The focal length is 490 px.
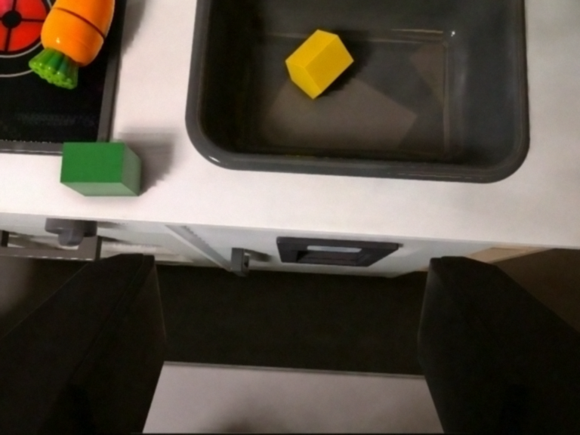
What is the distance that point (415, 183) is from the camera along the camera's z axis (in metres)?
0.340

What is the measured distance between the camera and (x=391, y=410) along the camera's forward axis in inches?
16.58

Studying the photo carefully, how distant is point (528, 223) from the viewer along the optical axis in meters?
0.335

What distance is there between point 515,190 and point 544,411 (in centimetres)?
31.2

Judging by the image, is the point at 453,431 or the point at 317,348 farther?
the point at 317,348

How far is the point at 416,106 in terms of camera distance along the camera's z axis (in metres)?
0.416

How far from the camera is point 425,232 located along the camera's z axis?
333mm

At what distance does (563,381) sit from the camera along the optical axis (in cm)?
6.1

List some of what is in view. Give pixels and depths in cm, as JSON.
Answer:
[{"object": "green block", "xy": [113, 161], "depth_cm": 30.3}, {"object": "carrot", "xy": [69, 31], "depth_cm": 31.7}, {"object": "yellow block", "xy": [307, 62], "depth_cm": 38.1}]

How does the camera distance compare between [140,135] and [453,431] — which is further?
[140,135]

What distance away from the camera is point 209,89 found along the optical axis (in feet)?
1.170

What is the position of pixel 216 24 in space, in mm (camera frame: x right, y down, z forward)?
(-56, -146, 368)

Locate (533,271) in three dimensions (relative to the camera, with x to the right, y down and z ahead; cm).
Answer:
(44.2, 9.8, 88.2)

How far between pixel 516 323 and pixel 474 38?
0.391m

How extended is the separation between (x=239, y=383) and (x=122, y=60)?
0.280 meters

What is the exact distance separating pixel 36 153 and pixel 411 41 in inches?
12.45

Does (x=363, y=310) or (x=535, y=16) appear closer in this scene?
(x=535, y=16)

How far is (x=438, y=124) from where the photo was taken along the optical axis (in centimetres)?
41.3
